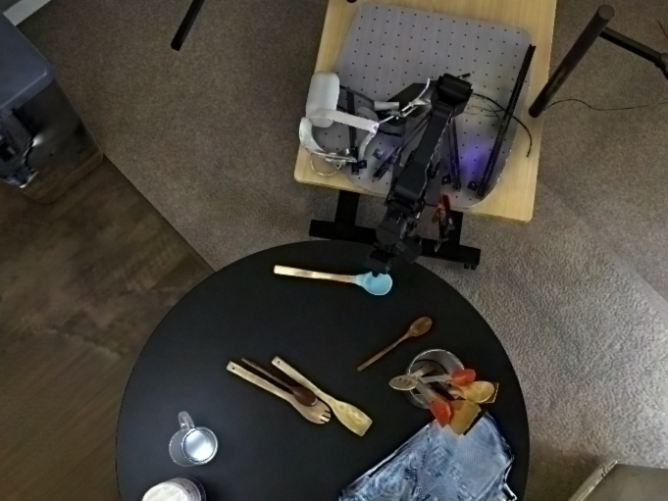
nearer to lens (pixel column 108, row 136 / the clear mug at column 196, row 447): The clear mug at column 196, row 447.
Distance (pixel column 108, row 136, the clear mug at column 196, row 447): 1.54 meters.
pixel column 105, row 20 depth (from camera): 2.79 meters.
